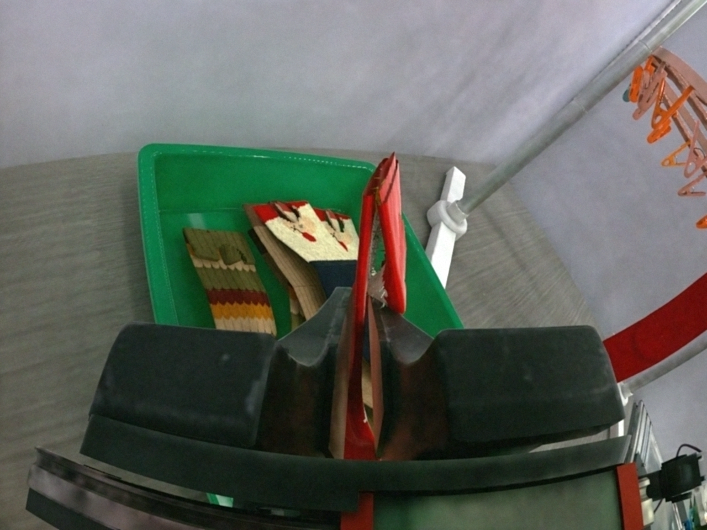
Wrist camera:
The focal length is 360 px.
| the pink round clip hanger seen at <662, 63> observed depth | 24.9 centimeters |
| distance camera to the dark blue sock seen at <328, 270> | 27.6 centimeters |
| the green striped sock seen at <217, 256> observed depth | 25.9 centimeters |
| lens-to-point <696, 157> distance | 21.9 centimeters |
| point <239, 426> depth value | 2.9 centimeters |
| point <221, 231> distance from viewpoint | 28.6 centimeters |
| point <179, 287> rearward offset from point <395, 250> | 14.5 centimeters |
| lens-to-point <379, 326> distance | 10.0 centimeters |
